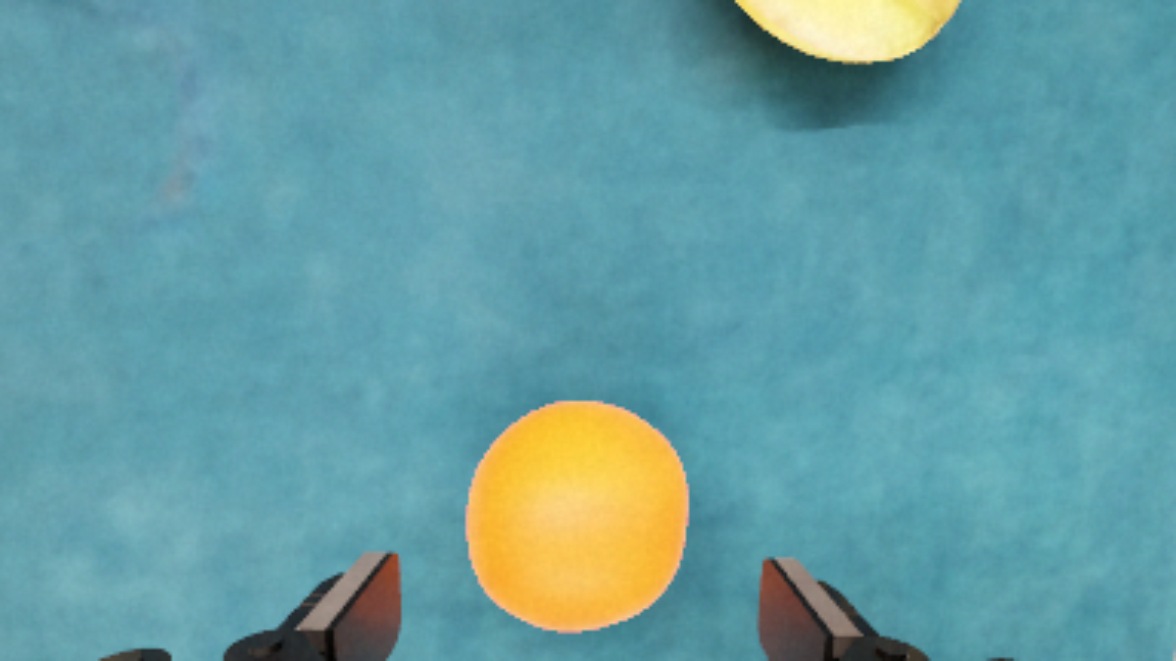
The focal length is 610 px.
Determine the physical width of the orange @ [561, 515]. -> 67 millimetres.
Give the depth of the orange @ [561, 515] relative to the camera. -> 171 millimetres.
